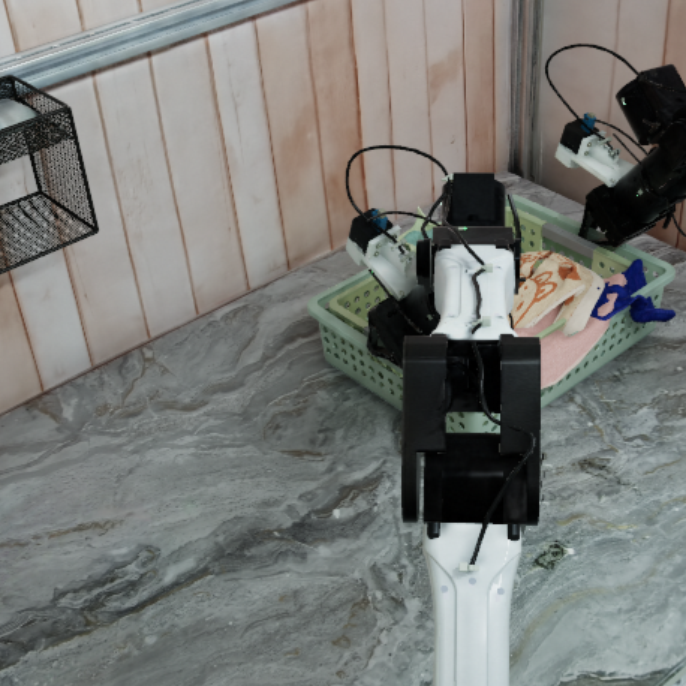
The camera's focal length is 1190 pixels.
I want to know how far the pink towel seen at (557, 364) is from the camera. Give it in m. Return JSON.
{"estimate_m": 1.20}

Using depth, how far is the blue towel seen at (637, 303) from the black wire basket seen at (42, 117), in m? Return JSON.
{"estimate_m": 0.63}

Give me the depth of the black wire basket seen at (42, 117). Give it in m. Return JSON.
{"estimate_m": 1.03}

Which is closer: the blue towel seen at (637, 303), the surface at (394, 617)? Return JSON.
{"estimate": "surface at (394, 617)"}

